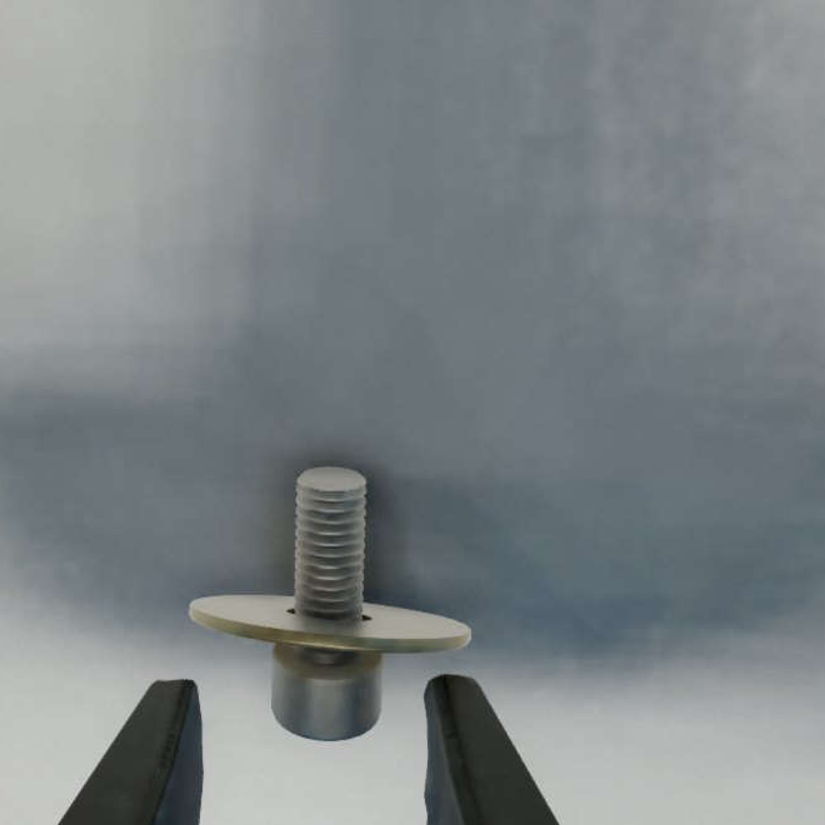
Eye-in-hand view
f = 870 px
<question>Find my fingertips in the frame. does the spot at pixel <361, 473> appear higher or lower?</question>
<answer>higher</answer>
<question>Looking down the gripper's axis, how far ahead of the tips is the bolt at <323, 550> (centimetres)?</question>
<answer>approx. 0.8 centimetres</answer>
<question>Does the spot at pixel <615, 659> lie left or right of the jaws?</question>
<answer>right</answer>
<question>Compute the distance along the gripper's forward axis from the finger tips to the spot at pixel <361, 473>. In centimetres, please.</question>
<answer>approx. 1.8 centimetres</answer>
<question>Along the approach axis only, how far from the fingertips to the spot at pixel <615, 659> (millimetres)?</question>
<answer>approx. 19 millimetres</answer>
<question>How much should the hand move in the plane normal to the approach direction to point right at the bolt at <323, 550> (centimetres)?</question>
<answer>right by 0.1 centimetres; up by 1.7 centimetres</answer>
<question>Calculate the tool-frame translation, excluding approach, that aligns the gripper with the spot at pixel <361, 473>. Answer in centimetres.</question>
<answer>right by 0.5 centimetres; up by 2.0 centimetres</answer>
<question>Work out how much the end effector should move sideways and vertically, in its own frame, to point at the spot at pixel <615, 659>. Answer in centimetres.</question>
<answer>right by 4.2 centimetres; down by 1.3 centimetres</answer>
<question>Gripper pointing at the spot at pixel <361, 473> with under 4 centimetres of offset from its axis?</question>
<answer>yes</answer>
